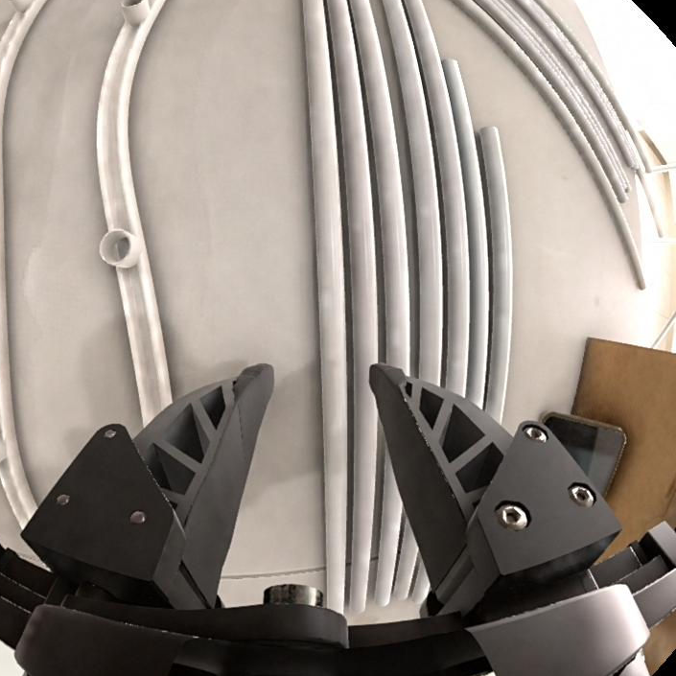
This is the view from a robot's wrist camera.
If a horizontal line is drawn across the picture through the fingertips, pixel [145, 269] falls above it.
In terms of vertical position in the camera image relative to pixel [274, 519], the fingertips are further up.
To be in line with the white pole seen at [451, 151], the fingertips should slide 0.075m to the right.
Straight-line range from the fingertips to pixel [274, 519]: 0.102m.
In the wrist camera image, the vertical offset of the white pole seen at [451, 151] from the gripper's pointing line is 0.101m up.
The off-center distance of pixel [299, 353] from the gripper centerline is 0.007m to the left.
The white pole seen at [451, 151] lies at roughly 0.147m from the camera.
